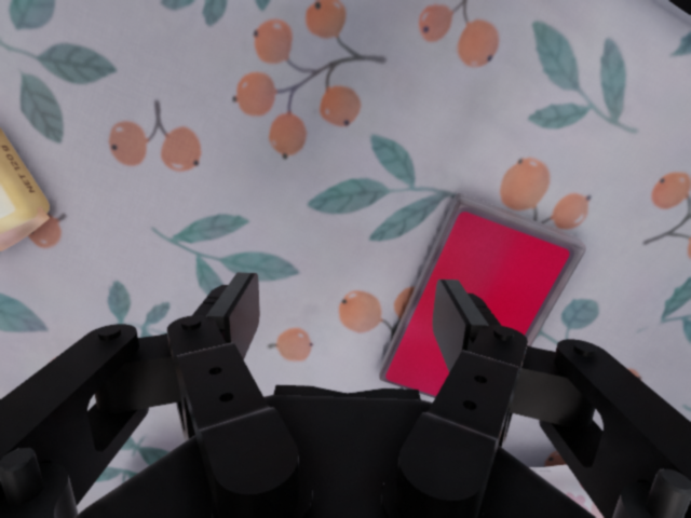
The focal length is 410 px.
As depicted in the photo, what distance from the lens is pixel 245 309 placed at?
0.439 ft

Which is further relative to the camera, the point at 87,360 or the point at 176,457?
the point at 87,360

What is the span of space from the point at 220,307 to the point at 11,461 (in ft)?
0.199

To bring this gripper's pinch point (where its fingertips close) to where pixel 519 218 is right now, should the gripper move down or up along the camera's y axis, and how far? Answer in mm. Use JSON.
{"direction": "up", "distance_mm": 38}

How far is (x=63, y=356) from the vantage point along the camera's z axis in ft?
0.305

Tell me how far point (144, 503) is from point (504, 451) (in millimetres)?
60

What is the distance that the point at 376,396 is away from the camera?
0.284ft

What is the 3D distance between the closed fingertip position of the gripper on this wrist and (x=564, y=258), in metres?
0.147

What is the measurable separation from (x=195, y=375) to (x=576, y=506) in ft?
0.225

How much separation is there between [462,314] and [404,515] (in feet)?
0.235

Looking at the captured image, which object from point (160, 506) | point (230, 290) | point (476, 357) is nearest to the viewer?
point (160, 506)

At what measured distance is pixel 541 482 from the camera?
0.067 metres

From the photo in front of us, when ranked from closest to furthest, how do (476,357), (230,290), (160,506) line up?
(160,506) → (476,357) → (230,290)

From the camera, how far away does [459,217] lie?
0.741 feet

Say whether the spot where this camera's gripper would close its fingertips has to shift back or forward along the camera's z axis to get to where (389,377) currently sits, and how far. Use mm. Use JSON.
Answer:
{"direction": "forward", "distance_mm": 104}

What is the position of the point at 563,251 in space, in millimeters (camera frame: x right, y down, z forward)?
(123, -4, 231)

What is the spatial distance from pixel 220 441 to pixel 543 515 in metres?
0.049

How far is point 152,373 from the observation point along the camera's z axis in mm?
103

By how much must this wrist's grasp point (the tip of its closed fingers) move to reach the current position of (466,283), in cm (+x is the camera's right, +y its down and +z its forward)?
(7.0, -0.1, 8.4)

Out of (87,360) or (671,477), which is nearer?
(671,477)

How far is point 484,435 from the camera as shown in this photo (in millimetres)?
65

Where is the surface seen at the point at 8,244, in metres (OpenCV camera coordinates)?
(-0.197, -0.009, 0.240)

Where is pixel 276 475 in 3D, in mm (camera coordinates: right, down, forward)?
(-9, 29, 56)

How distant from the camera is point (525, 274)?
23.6cm

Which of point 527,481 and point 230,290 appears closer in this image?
point 527,481

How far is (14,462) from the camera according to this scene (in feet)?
0.214
